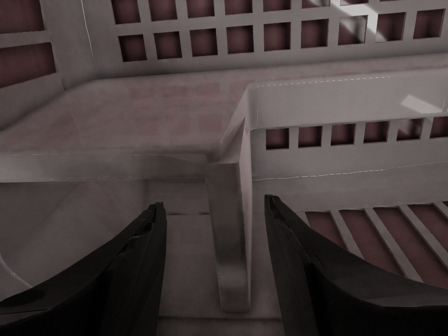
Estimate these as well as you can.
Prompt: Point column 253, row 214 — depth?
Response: Depth: 19.8 cm.

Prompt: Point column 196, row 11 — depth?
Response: Depth: 18.6 cm.

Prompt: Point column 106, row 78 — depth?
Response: Depth: 18.9 cm.

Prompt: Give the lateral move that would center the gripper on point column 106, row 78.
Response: 6.1 cm left, approximately.

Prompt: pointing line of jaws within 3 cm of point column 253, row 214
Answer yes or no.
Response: No

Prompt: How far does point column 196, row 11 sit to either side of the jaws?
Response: Roughly 0.9 cm left for point column 196, row 11.

